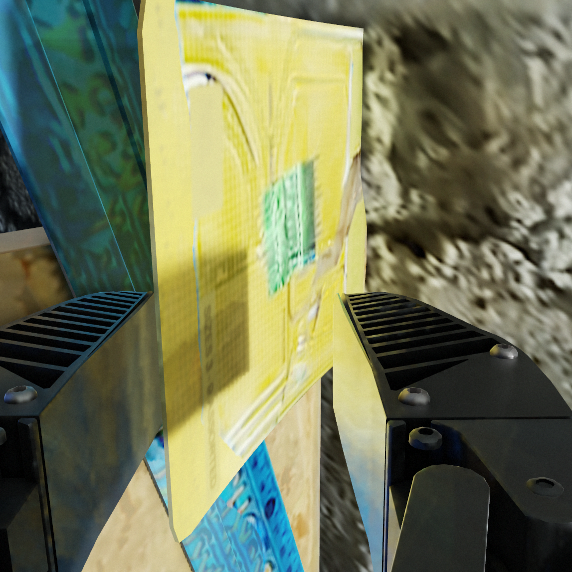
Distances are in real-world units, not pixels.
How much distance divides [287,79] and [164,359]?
79 millimetres

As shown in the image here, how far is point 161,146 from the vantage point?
0.11 meters

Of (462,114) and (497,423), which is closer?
(497,423)

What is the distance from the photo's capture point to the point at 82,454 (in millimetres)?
94

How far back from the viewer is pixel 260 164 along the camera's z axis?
0.15 meters

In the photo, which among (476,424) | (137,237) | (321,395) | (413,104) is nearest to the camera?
(476,424)

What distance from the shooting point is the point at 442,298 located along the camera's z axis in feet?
0.70

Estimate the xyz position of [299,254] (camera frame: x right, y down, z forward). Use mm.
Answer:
(4, -8, 181)

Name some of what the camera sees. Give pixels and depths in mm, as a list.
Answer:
- yellow rectangular panel (226, 286): 143 mm

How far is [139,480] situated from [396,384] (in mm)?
102

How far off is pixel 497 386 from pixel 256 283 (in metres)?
0.08

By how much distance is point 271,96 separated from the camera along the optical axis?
0.15 meters

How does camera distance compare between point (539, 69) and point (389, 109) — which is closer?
point (539, 69)

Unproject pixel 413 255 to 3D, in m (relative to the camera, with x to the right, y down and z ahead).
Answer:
(0.041, -0.010, 0.219)

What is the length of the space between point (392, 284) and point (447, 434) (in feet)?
0.49

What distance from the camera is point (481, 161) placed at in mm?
190

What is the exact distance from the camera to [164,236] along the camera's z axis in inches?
4.58

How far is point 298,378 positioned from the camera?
190 millimetres
